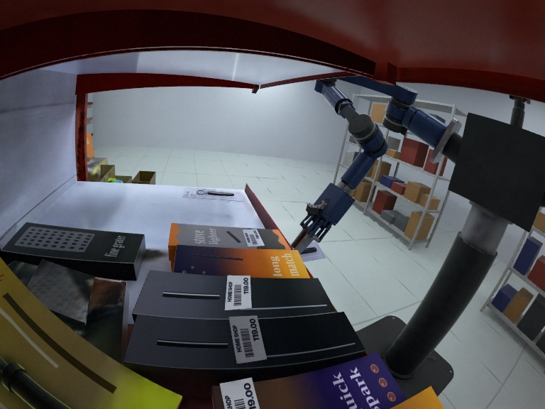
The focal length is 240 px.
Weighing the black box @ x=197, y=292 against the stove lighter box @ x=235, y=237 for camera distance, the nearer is the black box.
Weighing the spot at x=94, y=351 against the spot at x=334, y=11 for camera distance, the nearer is the spot at x=334, y=11.
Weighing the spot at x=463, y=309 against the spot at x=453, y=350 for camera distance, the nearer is the spot at x=463, y=309.
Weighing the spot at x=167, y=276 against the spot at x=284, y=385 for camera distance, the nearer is the spot at x=284, y=385.
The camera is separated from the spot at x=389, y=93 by 70.5 centimetres.
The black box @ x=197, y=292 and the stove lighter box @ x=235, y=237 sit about 14.6 centimetres from each other.
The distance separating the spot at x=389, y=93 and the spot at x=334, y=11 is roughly 74.8 centimetres.
